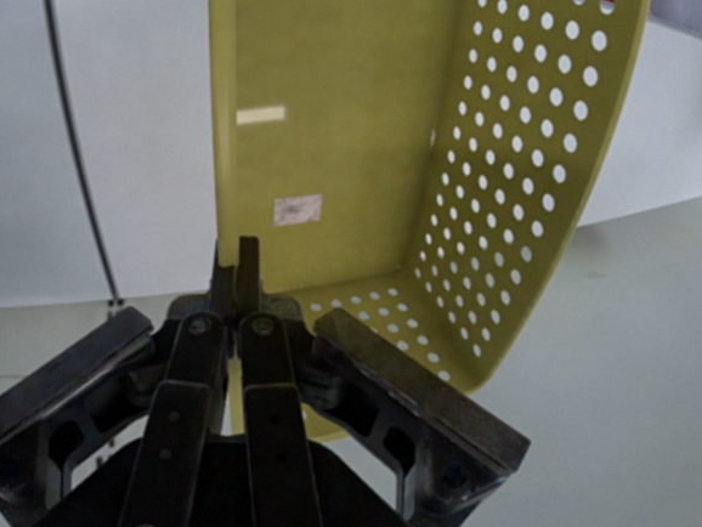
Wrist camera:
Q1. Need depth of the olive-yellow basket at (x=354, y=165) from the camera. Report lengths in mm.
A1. 263 millimetres.

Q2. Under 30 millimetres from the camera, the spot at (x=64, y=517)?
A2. No.

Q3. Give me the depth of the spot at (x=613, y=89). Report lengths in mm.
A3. 154 millimetres.

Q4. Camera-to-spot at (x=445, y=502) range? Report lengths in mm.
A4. 80 millimetres.

